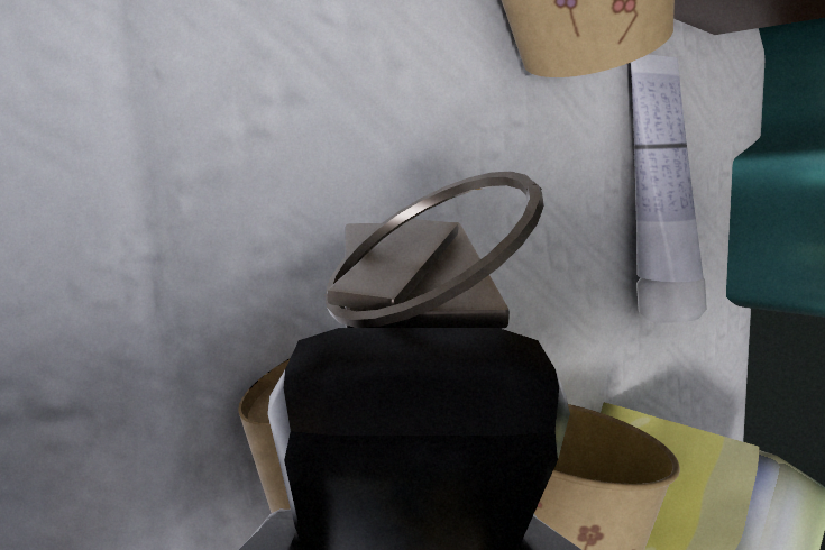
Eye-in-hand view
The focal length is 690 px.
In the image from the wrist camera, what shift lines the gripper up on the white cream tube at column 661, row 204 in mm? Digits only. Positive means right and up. [+121, +9]
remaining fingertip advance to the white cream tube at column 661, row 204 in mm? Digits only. 209
